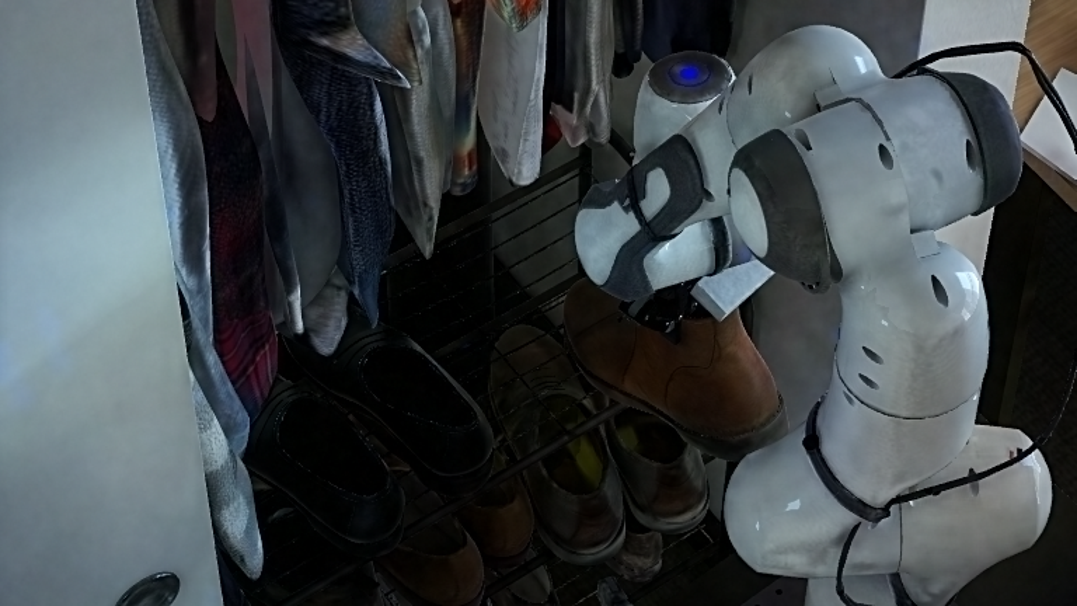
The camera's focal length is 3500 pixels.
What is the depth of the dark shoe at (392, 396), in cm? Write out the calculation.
Physical size ≈ 8.8 cm
Opposite edges: (372, 419), (429, 356)
Size in the image = √((429 - 372)² + (419 - 356)²) = 85 px
Depth = focal length · physical size / size in the image = 3500 · 8.8 / 85 = 362.4 cm
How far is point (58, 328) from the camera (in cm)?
252.2
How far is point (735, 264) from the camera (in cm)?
291.4
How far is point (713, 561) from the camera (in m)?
4.009
